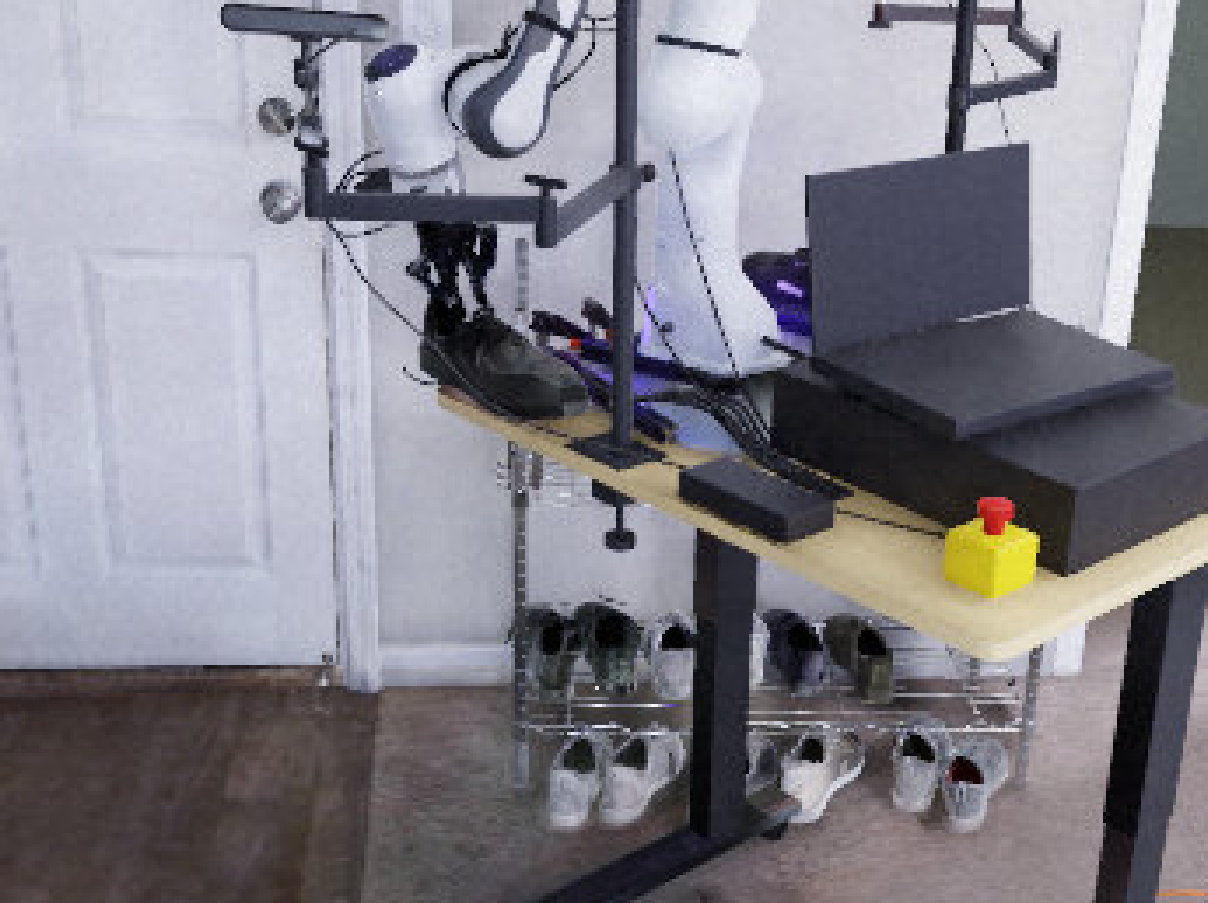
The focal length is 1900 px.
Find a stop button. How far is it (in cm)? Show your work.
Pixel: (985, 544)
Edges: (985, 598), (997, 497)
Span in pixels = √((997 − 985)² + (598 − 497)²) = 102 px
True span ≈ 10.8 cm
Distance = focal length × true span / span in pixels = 1900 × 10.8 / 102 = 201.2 cm
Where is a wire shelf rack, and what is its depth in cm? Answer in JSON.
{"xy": [519, 495], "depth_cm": 304.9}
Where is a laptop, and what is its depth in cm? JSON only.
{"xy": [1038, 365], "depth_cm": 227.6}
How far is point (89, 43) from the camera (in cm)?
304.1
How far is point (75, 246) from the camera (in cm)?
317.3
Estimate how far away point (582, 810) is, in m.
3.24
